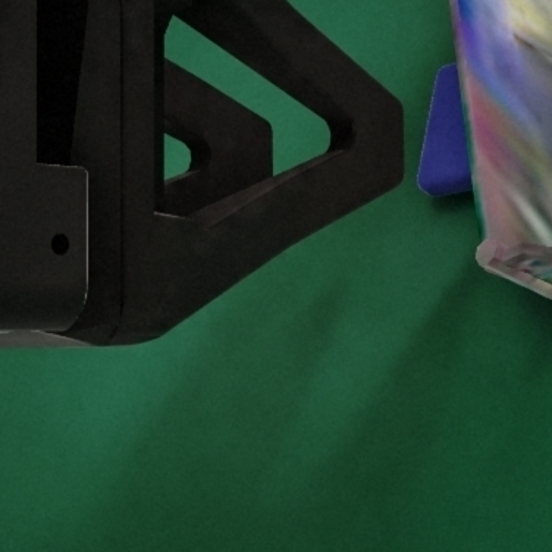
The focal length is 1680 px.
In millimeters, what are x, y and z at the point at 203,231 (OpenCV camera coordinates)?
(-10, -6, 230)

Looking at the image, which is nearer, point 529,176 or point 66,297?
point 66,297

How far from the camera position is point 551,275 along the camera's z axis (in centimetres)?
27.5

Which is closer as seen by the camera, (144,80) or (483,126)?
(144,80)

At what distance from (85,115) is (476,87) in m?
0.096

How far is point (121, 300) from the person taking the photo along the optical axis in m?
0.215

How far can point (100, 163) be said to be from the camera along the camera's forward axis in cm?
21.4

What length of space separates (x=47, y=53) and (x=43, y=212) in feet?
0.116

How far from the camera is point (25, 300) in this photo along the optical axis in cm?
19.1

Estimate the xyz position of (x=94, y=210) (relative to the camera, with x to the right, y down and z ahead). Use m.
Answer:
(-0.023, -0.008, 0.213)

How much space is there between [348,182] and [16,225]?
88 millimetres

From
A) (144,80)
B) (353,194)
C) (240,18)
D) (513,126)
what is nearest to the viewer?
(144,80)

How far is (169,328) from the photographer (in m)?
0.222

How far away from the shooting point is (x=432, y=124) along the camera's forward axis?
12.54 inches

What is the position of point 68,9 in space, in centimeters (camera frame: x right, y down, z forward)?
(-2.7, -3.4, 21.7)

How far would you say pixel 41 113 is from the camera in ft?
0.724

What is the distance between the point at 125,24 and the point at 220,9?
30 millimetres

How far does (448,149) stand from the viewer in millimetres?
312

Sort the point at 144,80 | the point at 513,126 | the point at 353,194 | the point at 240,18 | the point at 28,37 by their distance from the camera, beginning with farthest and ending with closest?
the point at 513,126 > the point at 353,194 > the point at 240,18 > the point at 144,80 > the point at 28,37

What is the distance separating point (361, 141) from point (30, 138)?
0.293ft

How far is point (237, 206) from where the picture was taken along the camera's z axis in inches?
9.60

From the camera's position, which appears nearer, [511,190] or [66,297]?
[66,297]

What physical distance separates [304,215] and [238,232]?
21mm
